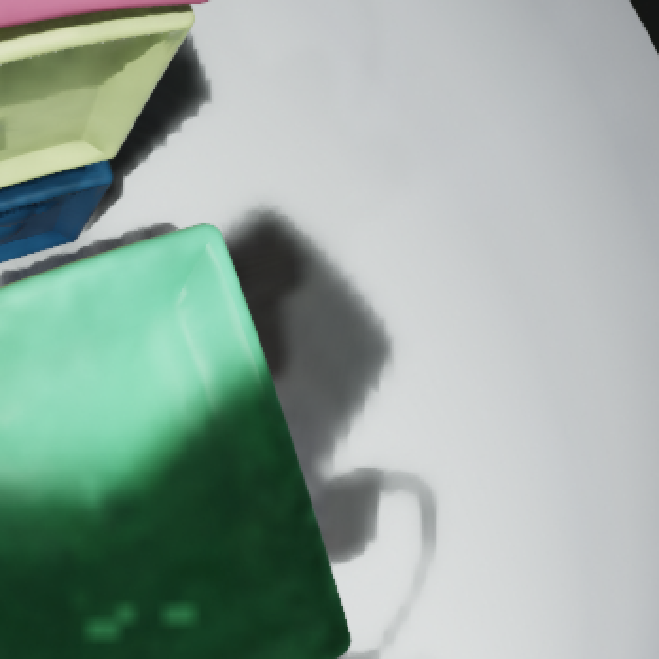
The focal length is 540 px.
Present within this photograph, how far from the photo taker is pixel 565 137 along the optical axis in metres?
0.301

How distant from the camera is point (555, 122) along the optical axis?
0.297 metres

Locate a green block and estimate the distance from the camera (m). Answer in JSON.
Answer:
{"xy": [101, 603], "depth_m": 0.045}

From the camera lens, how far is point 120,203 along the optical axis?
15.3 cm

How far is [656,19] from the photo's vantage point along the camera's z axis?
60.2 cm

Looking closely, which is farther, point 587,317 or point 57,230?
point 587,317

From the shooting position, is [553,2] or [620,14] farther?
[620,14]

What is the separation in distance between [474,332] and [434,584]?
109 mm

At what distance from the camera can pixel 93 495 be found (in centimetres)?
4.6

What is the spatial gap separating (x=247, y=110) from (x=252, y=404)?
0.153m

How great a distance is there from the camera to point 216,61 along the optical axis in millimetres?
176

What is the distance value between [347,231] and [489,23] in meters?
0.183

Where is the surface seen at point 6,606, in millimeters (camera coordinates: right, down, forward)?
(-30, 27, 40)

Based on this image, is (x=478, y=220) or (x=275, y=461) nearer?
(x=275, y=461)

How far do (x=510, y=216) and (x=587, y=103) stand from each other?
0.508ft

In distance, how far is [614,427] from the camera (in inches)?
12.13

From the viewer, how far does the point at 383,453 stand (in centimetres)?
20.1

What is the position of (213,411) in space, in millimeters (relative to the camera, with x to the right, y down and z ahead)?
(-12, 8, 54)
